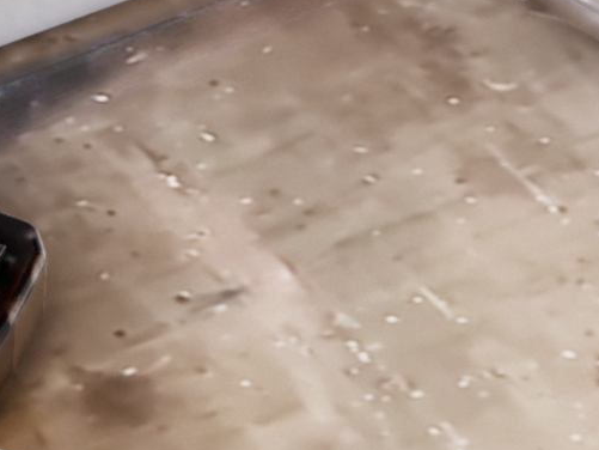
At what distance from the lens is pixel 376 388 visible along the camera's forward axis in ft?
2.905

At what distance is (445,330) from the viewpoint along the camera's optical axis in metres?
0.908

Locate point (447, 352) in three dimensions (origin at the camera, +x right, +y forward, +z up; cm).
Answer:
(4.9, 90.1, -4.2)

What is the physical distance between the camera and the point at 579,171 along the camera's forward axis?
0.975 m

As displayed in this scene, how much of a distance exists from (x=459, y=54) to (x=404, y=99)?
3.6cm

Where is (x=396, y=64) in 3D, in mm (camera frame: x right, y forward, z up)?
(36, 1008, 60)

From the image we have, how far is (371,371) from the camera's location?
89.1 cm

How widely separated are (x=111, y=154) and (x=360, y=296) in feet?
0.350

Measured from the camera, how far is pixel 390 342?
0.902 m

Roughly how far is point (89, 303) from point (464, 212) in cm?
14.2

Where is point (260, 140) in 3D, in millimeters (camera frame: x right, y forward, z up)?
(-14, 969, 30)

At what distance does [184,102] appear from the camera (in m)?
0.980

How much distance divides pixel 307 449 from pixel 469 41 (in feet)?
0.727

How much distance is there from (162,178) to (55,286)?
67 millimetres

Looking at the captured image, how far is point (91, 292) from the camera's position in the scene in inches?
35.56

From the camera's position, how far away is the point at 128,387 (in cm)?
87.4

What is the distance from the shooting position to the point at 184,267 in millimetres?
917
